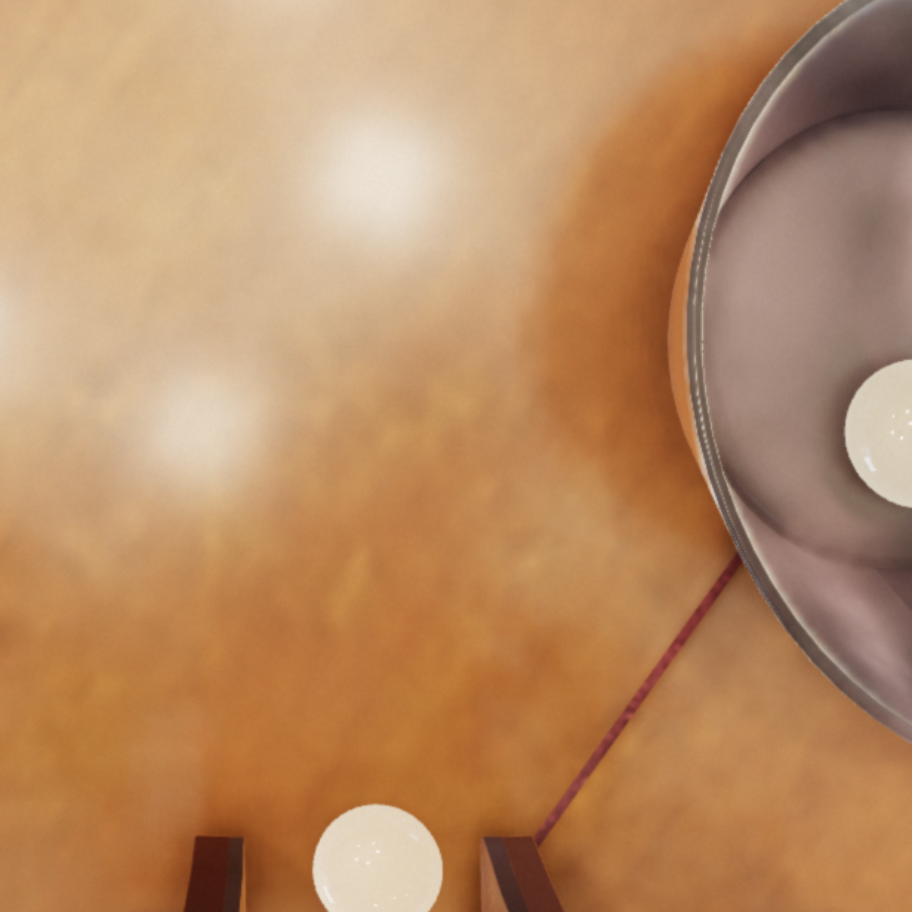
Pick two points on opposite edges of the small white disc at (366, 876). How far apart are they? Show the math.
Physical span ≈ 1.7 cm
Opposite edges: (324, 905), (430, 834)
Span in the image = √((430 − 324)² + (905 − 834)²) = 128 px
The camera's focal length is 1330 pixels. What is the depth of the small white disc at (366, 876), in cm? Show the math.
Distance = focal length × physical span ÷ span in the image = 1330 × 1.7 ÷ 128 = 17.7 cm
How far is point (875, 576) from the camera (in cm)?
18.3
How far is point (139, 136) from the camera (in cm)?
18.6
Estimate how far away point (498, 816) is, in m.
0.190
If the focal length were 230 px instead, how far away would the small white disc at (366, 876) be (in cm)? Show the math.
Distance = focal length × physical span ÷ span in the image = 230 × 1.7 ÷ 128 = 3.1 cm
